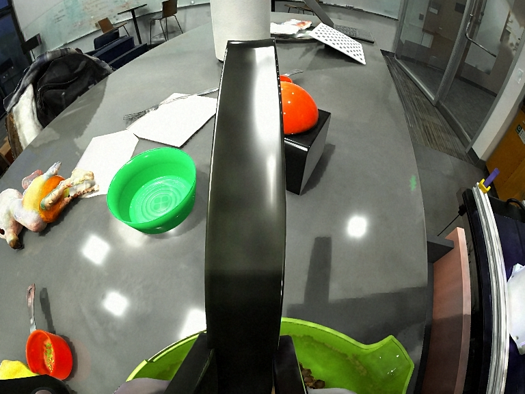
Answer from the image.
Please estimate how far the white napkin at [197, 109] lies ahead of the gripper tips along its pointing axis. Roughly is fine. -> Around 13 inches to go.
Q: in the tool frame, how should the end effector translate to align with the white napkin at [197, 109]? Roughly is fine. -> Slide 5 inches left and 11 inches up.
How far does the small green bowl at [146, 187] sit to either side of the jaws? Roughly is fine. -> Estimate: 6 inches left.
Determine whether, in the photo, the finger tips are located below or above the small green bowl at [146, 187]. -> In the photo, the finger tips are below the small green bowl at [146, 187].
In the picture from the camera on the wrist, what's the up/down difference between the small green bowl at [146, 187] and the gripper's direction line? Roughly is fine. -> 4 inches up in the tool frame.
